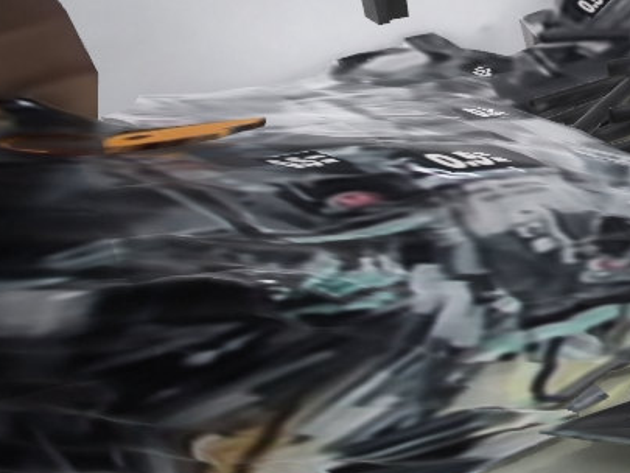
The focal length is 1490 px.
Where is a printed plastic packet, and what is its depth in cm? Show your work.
Location: (215, 301)
Endpoints: (144, 320), (477, 272)
Apparent size = √((477 - 144)² + (320 - 272)²) = 336 px
Real size ≈ 15.0 cm
Distance from the camera = focal length × real size / apparent size = 1490 × 15.0 / 336 = 66.5 cm
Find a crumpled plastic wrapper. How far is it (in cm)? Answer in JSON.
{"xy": [553, 35], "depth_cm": 103.9}
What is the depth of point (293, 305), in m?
0.624
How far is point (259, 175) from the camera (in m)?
0.744
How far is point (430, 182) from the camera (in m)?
0.733
